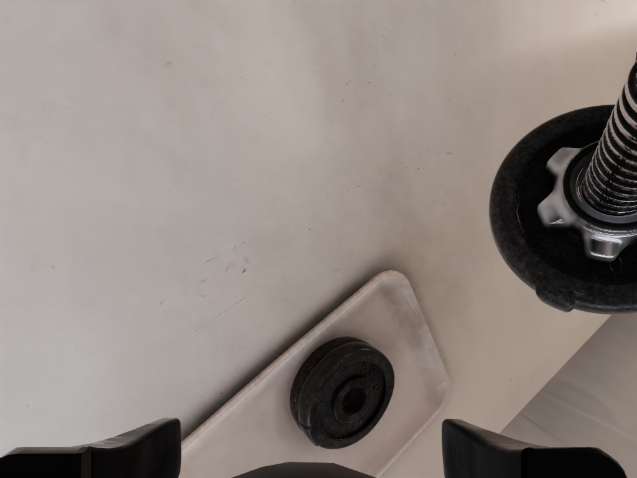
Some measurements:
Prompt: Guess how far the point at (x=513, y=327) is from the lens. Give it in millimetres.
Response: Approximately 541 mm.

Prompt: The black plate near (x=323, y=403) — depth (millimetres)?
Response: Approximately 360 mm.

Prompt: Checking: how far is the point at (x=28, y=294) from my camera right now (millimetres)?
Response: Approximately 260 mm.

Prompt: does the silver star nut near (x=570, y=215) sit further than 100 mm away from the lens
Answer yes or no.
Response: Yes.

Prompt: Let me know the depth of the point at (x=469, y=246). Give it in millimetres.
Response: Approximately 463 mm.

